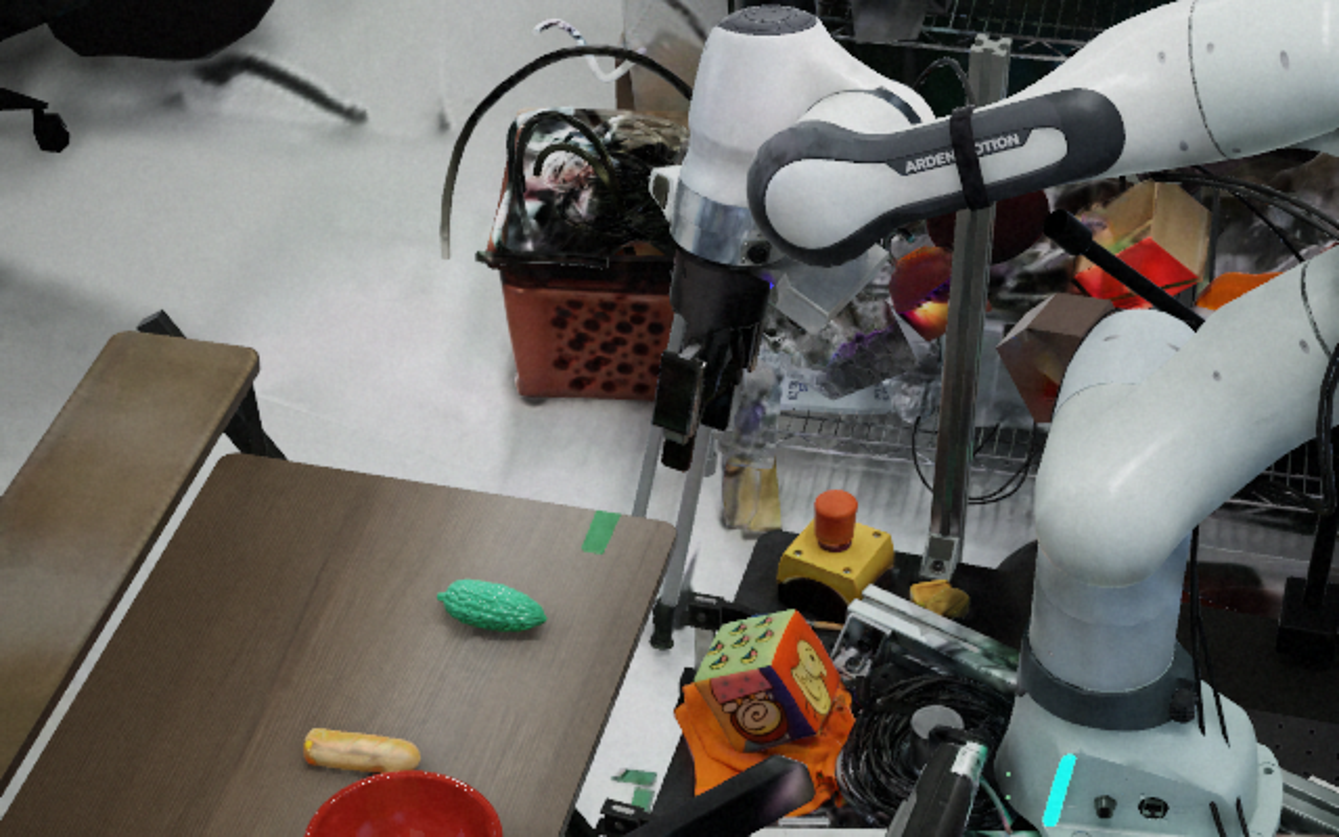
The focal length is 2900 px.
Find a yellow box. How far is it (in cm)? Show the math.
Position in the image: (842, 545)
Edges: (810, 613), (863, 525)
Size in the image = sqrt((863 - 810)^2 + (613 - 525)^2) = 103 px
True size: about 9.0 cm
Distance from the camera = focal length * true size / size in the image = 2900 * 9.0 / 103 = 253.4 cm
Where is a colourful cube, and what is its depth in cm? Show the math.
Position in the image: (787, 670)
Edges: (733, 621), (801, 738)
Size in the image = sqrt((801 - 733)^2 + (738 - 621)^2) = 135 px
True size: about 11.6 cm
Distance from the camera = focal length * true size / size in the image = 2900 * 11.6 / 135 = 249.2 cm
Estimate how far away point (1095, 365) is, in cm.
210.0
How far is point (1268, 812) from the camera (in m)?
2.256
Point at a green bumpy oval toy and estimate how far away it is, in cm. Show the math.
Position in the image: (505, 605)
Edges: (437, 596), (545, 616)
Size in the image = sqrt((545 - 437)^2 + (616 - 596)^2) = 110 px
True size: about 10.0 cm
Distance from the camera = focal length * true size / size in the image = 2900 * 10.0 / 110 = 263.6 cm
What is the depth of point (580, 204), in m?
3.806
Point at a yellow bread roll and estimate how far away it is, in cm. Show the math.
Position in the image: (388, 758)
Edges: (303, 745), (420, 759)
Size in the image = sqrt((420 - 303)^2 + (759 - 745)^2) = 118 px
True size: about 9.9 cm
Distance from the camera = focal length * true size / size in the image = 2900 * 9.9 / 118 = 243.3 cm
